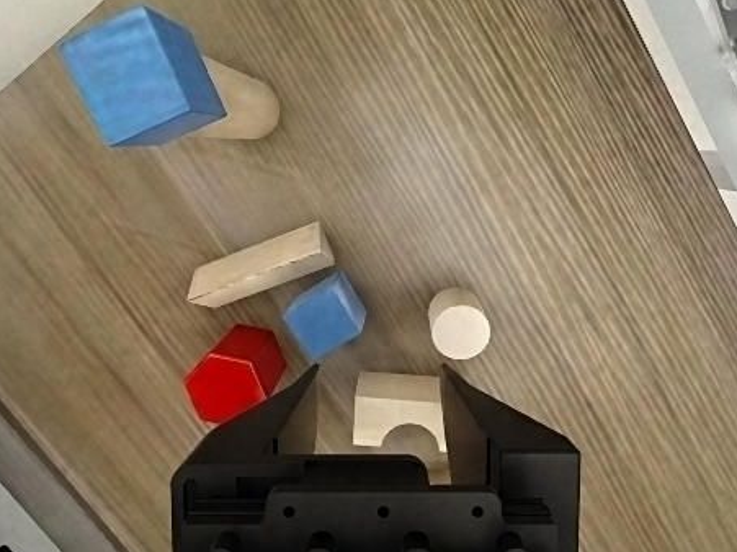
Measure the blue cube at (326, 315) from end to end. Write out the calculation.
Physical span: about 3.9 cm
Edge pixels: (295, 335), (357, 297)
Apparent span = sqrt((357 - 295)^2 + (335 - 297)^2) = 73 px
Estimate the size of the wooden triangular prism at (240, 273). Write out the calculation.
Physical span: about 7.7 cm
Edge pixels: (189, 292), (328, 242)
Apparent span = sqrt((328 - 189)^2 + (292 - 242)^2) = 148 px
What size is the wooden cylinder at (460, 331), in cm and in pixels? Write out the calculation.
Physical span: about 3.8 cm
Edge pixels: (442, 290), (472, 357)
Apparent span = sqrt((472 - 442)^2 + (357 - 290)^2) = 73 px
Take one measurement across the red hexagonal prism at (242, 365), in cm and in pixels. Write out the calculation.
Physical span: about 5.2 cm
Edge pixels: (189, 395), (279, 345)
Apparent span = sqrt((279 - 189)^2 + (395 - 345)^2) = 103 px
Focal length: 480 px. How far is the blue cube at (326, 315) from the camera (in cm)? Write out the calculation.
Distance = focal length * physical span / apparent span = 480 * 3.9 / 73 = 25.6 cm
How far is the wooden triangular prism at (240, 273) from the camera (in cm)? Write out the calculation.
Distance = focal length * physical span / apparent span = 480 * 7.7 / 148 = 25.0 cm
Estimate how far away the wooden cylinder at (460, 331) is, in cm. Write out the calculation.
Distance = focal length * physical span / apparent span = 480 * 3.8 / 73 = 25.0 cm
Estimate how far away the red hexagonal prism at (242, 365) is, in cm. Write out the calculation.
Distance = focal length * physical span / apparent span = 480 * 5.2 / 103 = 24.2 cm
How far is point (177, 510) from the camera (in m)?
0.11
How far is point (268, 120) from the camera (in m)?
0.23
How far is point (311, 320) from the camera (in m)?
0.24
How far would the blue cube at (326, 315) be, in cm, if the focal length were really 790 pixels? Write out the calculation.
Distance = focal length * physical span / apparent span = 790 * 3.9 / 73 = 42.2 cm
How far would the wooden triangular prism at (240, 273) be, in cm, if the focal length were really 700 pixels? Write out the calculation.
Distance = focal length * physical span / apparent span = 700 * 7.7 / 148 = 36.4 cm
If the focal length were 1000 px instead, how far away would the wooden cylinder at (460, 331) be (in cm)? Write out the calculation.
Distance = focal length * physical span / apparent span = 1000 * 3.8 / 73 = 52.1 cm
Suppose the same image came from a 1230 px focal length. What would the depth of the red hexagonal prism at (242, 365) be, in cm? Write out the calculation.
Distance = focal length * physical span / apparent span = 1230 * 5.2 / 103 = 62.1 cm
